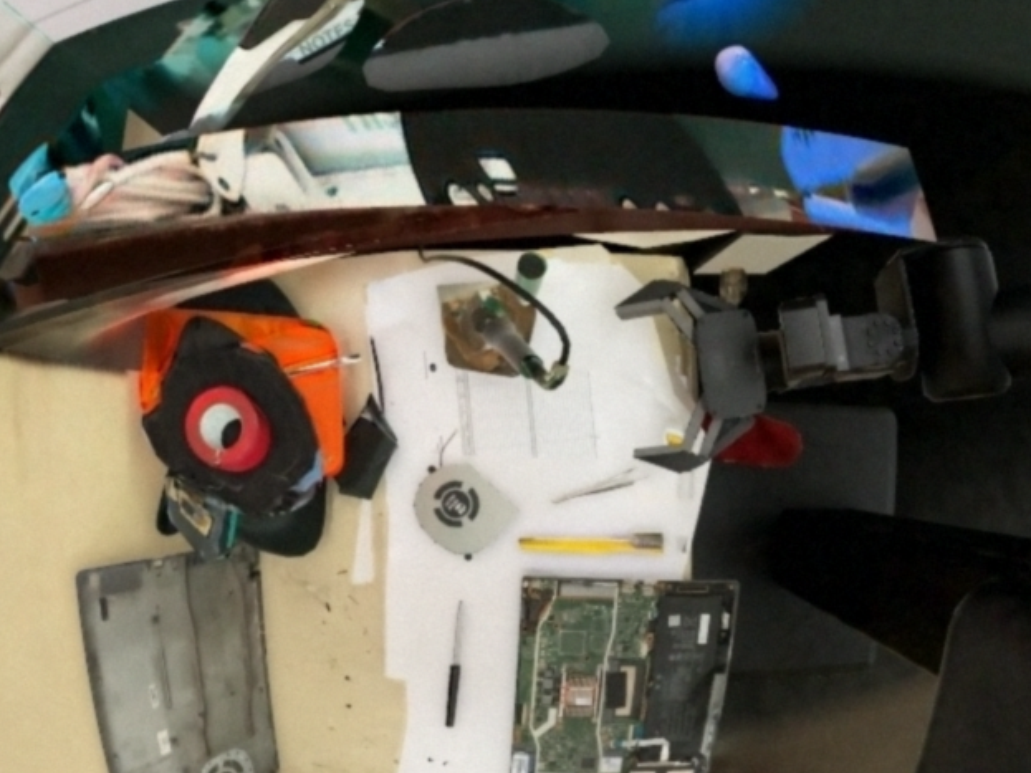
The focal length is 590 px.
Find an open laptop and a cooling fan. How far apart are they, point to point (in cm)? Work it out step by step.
Open laptop: at (581, 720), depth: about 52.0 cm
Cooling fan: at (450, 502), depth: about 56.6 cm
Offset in the image plane: about 25.6 cm
Depth offset = 56.6 - 52.0 = 4.6 cm
Total distance = sqrt(offset in the image plane^2 + depth offset^2) = sqrt(25.6^2 + 4.6^2) = 26.0 cm
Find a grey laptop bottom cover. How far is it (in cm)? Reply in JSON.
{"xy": [158, 735], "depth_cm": 43.2}
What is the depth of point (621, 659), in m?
0.52
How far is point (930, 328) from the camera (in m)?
0.35
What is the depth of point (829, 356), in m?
0.29
